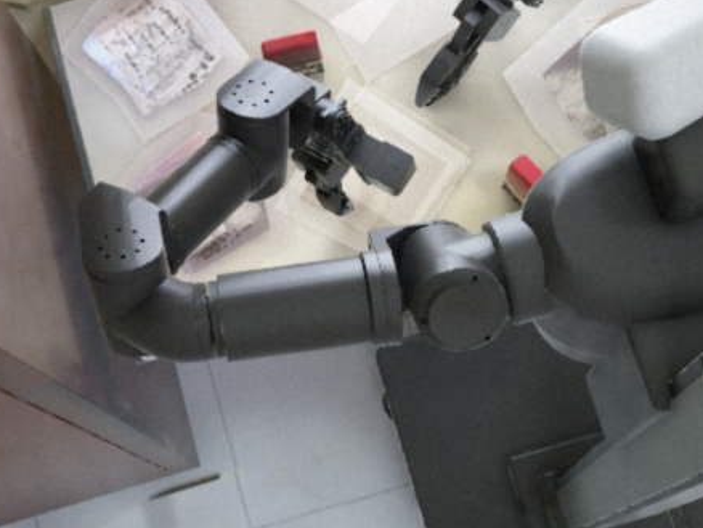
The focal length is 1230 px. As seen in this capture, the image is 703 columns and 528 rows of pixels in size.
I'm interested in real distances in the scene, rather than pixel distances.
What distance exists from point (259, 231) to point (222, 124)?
13.86 inches

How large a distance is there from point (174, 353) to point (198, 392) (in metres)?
1.361

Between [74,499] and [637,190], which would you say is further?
[74,499]

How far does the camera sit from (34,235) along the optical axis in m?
1.501

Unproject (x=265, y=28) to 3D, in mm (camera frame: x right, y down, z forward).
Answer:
(-120, -328, 1716)

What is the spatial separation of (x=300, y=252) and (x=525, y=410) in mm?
684

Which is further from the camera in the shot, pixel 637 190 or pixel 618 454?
pixel 618 454

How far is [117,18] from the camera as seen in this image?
1.721 meters

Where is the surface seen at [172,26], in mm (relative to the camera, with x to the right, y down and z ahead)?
(-249, -330, 1713)

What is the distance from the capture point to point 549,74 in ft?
5.474

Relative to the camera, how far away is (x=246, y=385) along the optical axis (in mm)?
2471

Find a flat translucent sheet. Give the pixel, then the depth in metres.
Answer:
[430,2], 1.711 metres

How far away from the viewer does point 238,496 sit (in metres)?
2.412

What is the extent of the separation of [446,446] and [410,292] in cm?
103.1

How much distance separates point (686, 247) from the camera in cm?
110.1

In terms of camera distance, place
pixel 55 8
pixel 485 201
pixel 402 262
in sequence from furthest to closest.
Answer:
pixel 55 8 > pixel 485 201 > pixel 402 262

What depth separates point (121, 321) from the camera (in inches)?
44.97

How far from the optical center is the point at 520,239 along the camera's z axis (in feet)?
3.702
